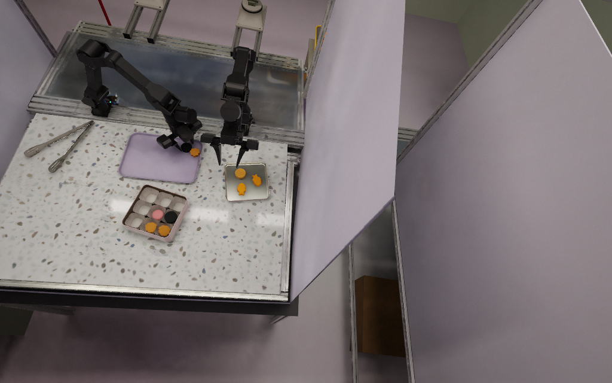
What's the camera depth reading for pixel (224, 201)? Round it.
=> 1.3 m
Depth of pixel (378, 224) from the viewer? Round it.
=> 2.4 m
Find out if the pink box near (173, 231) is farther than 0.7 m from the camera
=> yes
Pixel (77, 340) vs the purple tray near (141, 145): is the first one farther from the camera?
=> yes
